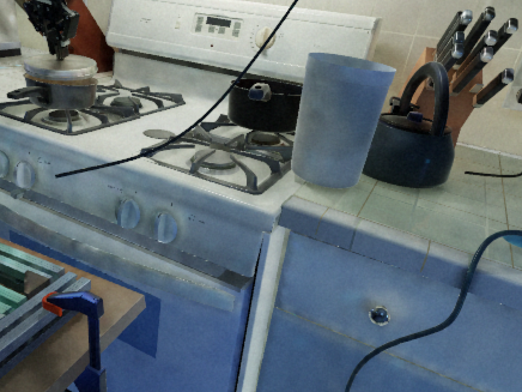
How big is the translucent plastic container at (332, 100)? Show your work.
True size ~ 23.7 cm
Edge pixels: (327, 186), (352, 57)
Size in pixels = sqrt((352 - 327)**2 + (186 - 57)**2) = 131 px
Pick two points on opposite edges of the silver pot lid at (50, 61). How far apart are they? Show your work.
True size ~ 15.0 cm
Edge pixels: (23, 61), (95, 61)
Size in pixels = 95 - 23 = 72 px
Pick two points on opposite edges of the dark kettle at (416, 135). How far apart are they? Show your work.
True size ~ 21.6 cm
Edge pixels: (401, 186), (440, 62)
Size in pixels = sqrt((440 - 401)**2 + (186 - 62)**2) = 130 px
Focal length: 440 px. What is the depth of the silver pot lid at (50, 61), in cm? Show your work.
Distance from the camera = focal length * true size / size in pixels = 440 * 15.0 / 72 = 91.7 cm
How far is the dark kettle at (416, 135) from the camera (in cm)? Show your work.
Distance from the camera = focal length * true size / size in pixels = 440 * 21.6 / 130 = 73.1 cm
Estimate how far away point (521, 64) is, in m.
0.970
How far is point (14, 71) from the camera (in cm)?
131.4
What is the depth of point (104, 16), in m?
1.447
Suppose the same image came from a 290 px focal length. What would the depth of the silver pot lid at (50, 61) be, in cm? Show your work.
Distance from the camera = focal length * true size / size in pixels = 290 * 15.0 / 72 = 60.4 cm
